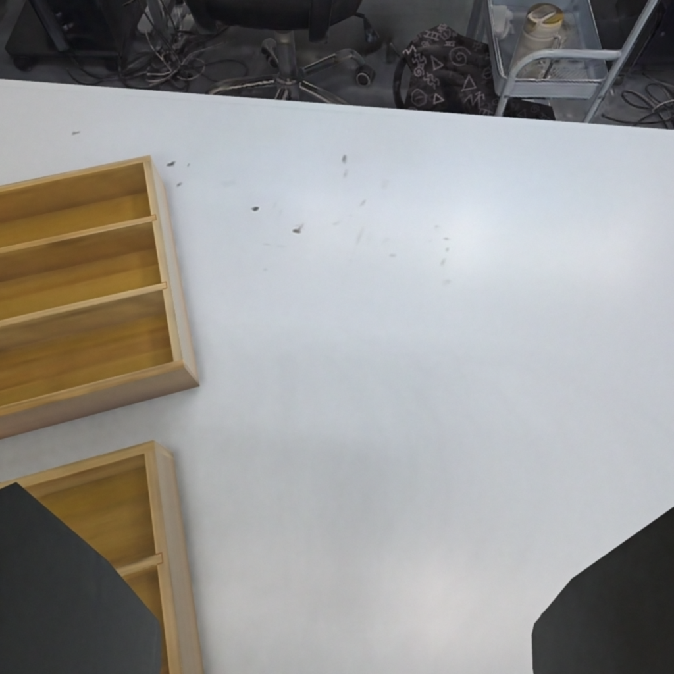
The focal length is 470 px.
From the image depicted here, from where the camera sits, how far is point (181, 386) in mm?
352

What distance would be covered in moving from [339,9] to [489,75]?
1.544ft

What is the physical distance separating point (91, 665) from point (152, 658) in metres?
0.023

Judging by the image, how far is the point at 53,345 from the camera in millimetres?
372

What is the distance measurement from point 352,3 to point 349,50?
452 mm

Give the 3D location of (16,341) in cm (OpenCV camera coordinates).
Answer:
(-25.0, 0.4, 36.3)

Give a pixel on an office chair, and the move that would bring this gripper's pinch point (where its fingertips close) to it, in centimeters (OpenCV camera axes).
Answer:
(272,18), offset (-15.6, -81.4, 103.0)

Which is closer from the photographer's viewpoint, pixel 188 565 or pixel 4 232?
pixel 188 565

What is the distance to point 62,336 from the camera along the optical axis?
37.3 cm

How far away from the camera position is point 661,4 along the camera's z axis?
1437mm

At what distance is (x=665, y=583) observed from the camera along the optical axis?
0.050 meters

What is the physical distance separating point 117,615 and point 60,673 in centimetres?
1.4

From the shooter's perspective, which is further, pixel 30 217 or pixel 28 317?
pixel 30 217

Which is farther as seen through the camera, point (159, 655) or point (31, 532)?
point (159, 655)

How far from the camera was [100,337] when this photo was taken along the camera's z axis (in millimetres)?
374

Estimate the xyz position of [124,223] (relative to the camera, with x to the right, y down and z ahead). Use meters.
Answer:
(-0.174, -0.093, 0.381)

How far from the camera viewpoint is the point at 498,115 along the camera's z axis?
118.9 centimetres

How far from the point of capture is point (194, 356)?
37.2 cm
